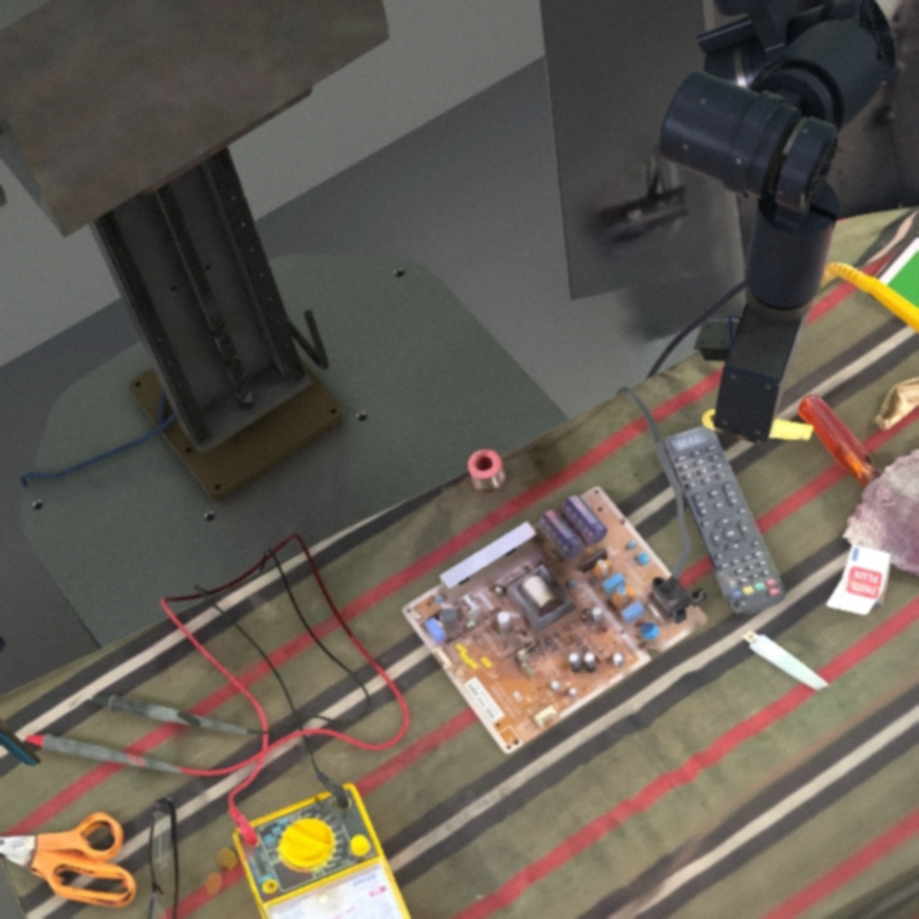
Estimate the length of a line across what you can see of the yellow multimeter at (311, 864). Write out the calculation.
Real size ≈ 10.1 cm
Endpoints: (251, 889), (377, 839)
Size in pixels = √((377 − 251)² + (889 − 839)²) = 136 px
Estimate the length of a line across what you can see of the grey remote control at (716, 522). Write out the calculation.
Real size ≈ 4.5 cm
Endpoints: (698, 530), (749, 510)
Size in pixels = √((749 − 698)² + (530 − 510)²) = 55 px
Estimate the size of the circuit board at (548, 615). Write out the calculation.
Real size ≈ 19.7 cm
Endpoints: (451, 680), (650, 548)
Size in pixels = √((650 − 451)² + (680 − 548)²) = 239 px
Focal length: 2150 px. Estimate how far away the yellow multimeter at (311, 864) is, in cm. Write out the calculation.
Distance from the camera = focal length × real size / size in pixels = 2150 × 10.1 / 136 = 159.7 cm
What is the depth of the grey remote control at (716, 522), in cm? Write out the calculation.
Distance from the camera = focal length × real size / size in pixels = 2150 × 4.5 / 55 = 175.9 cm
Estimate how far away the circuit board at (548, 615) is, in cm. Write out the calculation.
Distance from the camera = focal length × real size / size in pixels = 2150 × 19.7 / 239 = 177.2 cm
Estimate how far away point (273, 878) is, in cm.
160.6
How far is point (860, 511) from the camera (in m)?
1.740
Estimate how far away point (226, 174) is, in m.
1.995
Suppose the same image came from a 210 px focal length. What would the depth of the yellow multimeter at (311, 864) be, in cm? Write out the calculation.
Distance from the camera = focal length × real size / size in pixels = 210 × 10.1 / 136 = 15.6 cm
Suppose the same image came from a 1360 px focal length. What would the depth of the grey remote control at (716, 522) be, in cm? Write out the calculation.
Distance from the camera = focal length × real size / size in pixels = 1360 × 4.5 / 55 = 111.3 cm
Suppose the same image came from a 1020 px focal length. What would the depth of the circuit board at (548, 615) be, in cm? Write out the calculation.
Distance from the camera = focal length × real size / size in pixels = 1020 × 19.7 / 239 = 84.1 cm
